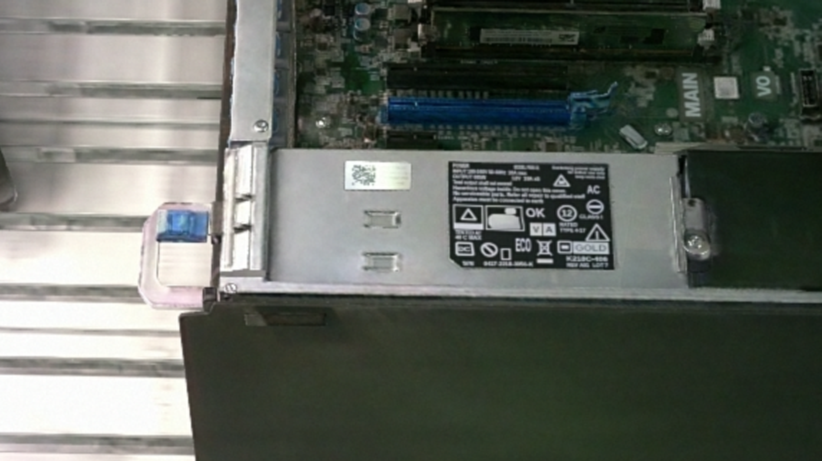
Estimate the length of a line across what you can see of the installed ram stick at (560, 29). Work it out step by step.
Real span ≈ 12.9 cm
Opposite edges: (433, 27), (698, 33)
Span in pixels = √((698 - 433)² + (33 - 27)²) = 265 px
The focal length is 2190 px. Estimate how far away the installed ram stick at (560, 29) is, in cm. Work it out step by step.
Distance from the camera = focal length × real span / span in pixels = 2190 × 12.9 / 265 = 106.6 cm
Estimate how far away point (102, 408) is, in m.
1.002
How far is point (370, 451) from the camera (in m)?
0.935
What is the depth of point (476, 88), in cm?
107.2
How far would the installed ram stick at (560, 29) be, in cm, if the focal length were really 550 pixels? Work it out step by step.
Distance from the camera = focal length × real span / span in pixels = 550 × 12.9 / 265 = 26.8 cm
